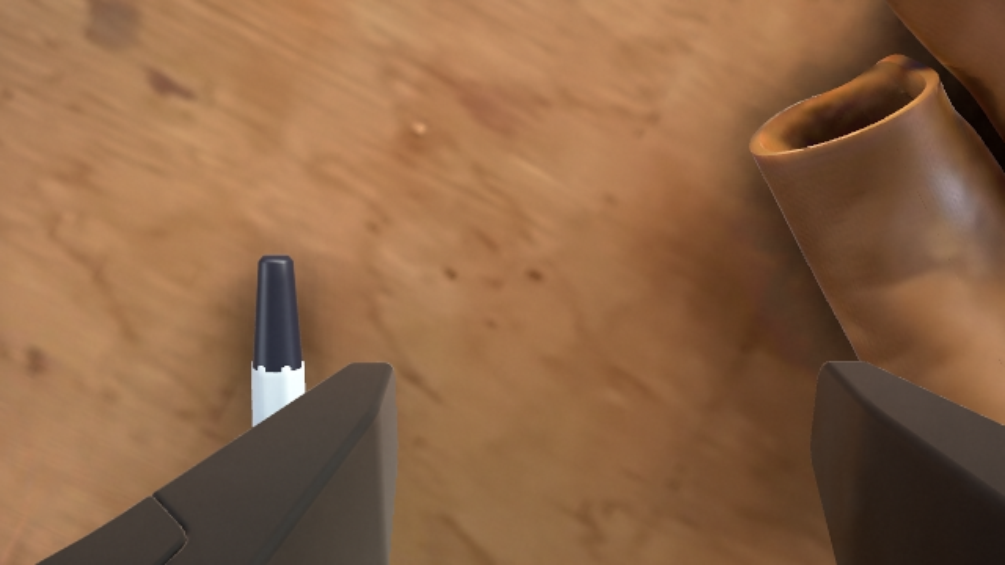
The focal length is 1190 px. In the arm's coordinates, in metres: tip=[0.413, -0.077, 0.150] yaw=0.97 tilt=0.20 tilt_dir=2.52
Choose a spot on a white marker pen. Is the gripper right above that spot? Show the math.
White marker pen: pixel (274, 297)
Where the gripper would land: (563, 276)
Error right in the picture: about -0.044 m
Error up in the picture: about -0.002 m
Picture right, in the arm's axes = (cos(yaw), sin(yaw)) = (cos(0.97), sin(0.97)) = (0.565, 0.825)
Picture up, in the arm's axes = (-sin(yaw), cos(yaw)) = (-0.825, 0.565)
Move = error right * picture right + error up * picture up = -0.044 * (0.565, 0.825) + (-0.002) * (-0.825, 0.565) = (-0.023, -0.037) m
Target = tip + move = (0.413, -0.077) + (-0.023, -0.037) = (0.390, -0.114) m
Distance to move = sqrt((-0.023)^2 + (-0.037)^2) = 0.044 m
Lined up (within 0.02 m)? 0.044 >= 0.02, so no
